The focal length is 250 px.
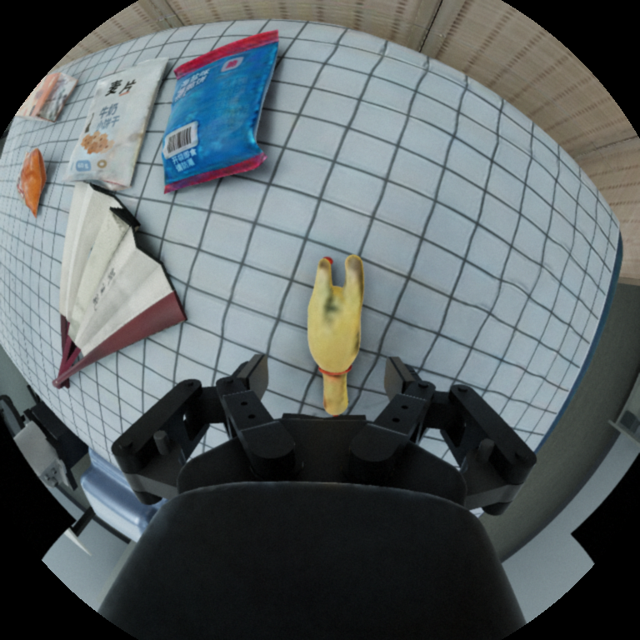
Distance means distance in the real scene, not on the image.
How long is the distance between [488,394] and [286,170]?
1.011 ft

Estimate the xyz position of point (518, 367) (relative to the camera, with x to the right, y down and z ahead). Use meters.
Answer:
(0.227, 0.055, 0.223)

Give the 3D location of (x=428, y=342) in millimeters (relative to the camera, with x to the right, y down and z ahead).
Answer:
(100, 21, 218)

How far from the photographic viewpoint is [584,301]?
0.197 m

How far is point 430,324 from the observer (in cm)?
21.5

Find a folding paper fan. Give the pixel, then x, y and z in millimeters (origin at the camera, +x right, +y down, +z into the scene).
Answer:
(91, 293), at (-260, -30, 204)

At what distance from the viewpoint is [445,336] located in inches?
8.48

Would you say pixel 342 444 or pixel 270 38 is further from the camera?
pixel 270 38

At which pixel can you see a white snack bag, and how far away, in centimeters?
(110, 169), 17.3 centimeters

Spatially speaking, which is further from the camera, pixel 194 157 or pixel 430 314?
pixel 430 314

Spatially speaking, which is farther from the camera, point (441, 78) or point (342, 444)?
point (441, 78)

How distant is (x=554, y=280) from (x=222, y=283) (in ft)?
1.155

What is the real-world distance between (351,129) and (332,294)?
0.151m

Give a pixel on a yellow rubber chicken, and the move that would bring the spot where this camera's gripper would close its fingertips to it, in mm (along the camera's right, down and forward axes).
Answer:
(326,349), offset (1, -9, 32)

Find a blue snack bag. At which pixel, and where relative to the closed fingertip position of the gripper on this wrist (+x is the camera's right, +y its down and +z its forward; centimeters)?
(242, 74), offset (-7.0, -24.2, -1.8)

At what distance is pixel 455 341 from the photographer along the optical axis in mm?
218

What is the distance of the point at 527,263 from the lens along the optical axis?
0.195 meters

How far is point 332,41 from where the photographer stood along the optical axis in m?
0.147

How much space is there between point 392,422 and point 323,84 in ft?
0.892

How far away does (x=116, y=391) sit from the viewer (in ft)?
0.847

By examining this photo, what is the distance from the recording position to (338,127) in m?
0.178
